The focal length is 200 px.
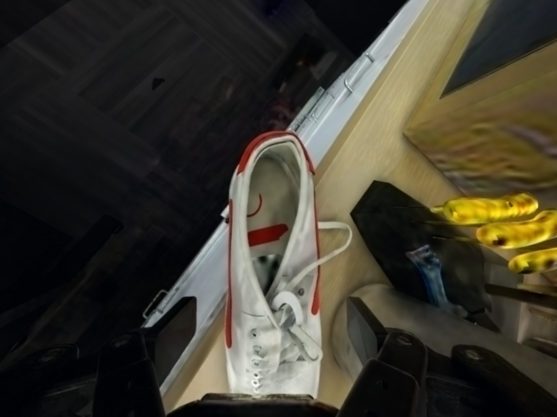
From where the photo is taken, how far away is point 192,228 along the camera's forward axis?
96.8cm

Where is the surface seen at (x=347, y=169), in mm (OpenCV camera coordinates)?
(77, -47, 220)

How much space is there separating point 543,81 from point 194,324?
287 millimetres

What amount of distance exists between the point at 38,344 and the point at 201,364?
1.116m

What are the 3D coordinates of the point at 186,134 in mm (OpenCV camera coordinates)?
(-451, -372, 957)

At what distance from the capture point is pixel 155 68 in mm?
914

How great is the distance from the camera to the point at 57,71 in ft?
2.647

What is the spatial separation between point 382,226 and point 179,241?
948mm

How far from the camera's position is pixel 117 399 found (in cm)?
4.8

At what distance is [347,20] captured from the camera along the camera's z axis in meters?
1.109

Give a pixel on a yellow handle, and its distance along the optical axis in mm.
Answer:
[452,210], 115 mm

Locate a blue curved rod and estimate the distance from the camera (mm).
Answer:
(434,286), 187 mm

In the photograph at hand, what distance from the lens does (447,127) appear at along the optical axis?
20.2 cm

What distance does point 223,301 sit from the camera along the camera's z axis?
225 millimetres

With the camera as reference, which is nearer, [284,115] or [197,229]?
[197,229]

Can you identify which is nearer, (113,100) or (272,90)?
(113,100)

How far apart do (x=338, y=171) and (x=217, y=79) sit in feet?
3.567

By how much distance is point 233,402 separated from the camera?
5.5 cm

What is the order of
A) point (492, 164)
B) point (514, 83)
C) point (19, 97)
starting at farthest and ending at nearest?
point (19, 97) > point (492, 164) > point (514, 83)
